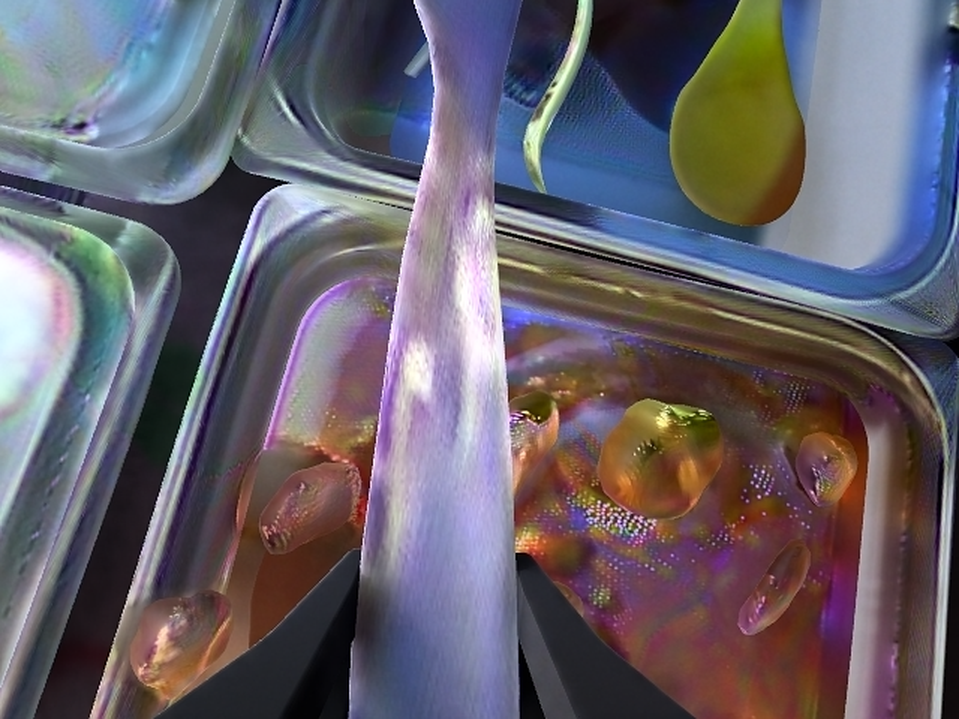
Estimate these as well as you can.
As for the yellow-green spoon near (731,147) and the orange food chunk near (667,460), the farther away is the yellow-green spoon.
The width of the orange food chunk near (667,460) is 40 mm.
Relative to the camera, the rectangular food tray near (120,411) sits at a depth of 197 mm.
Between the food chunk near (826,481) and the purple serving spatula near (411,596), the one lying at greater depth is the food chunk.
